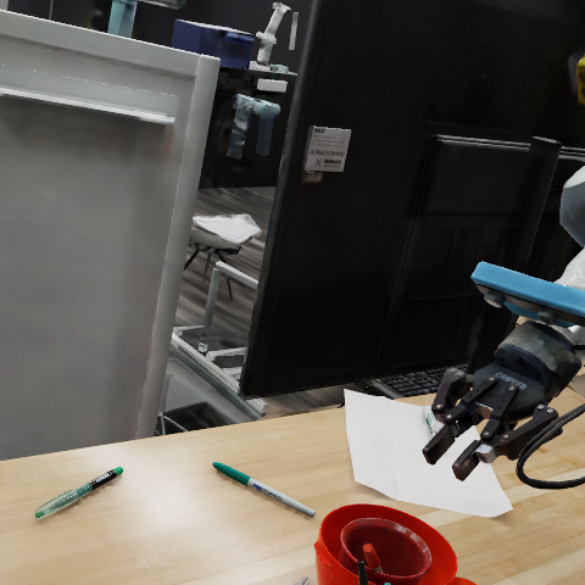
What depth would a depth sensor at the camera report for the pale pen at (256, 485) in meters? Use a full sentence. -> Seen from the camera, the pale pen at (256, 485) lies at a depth of 1.001 m.
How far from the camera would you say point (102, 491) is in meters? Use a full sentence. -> Measured from the camera, point (102, 491) is 0.939 m away.
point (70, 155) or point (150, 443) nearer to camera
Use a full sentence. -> Out of point (70, 155) and point (150, 443), closest to the camera is point (150, 443).
